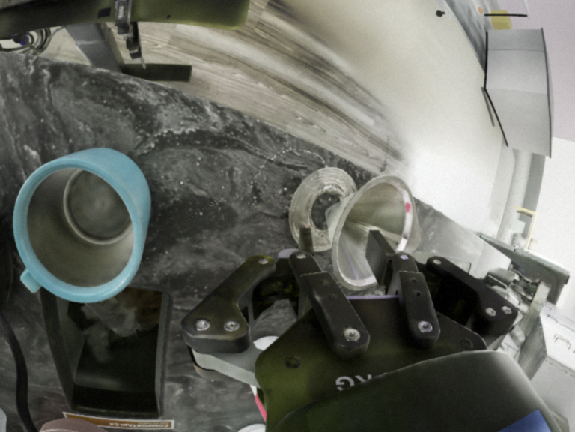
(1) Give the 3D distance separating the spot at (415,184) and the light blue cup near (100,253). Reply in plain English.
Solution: 2031 millimeters
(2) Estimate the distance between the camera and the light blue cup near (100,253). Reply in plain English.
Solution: The camera is 148 millimeters from the light blue cup near (100,253).
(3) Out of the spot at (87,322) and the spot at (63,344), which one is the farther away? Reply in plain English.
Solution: The spot at (87,322), it's more distant.
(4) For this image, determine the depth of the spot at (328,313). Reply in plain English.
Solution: Close to 76 millimeters.
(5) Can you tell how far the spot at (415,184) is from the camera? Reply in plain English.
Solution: Approximately 1793 millimeters.
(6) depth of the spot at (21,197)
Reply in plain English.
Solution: About 73 millimeters from the camera.
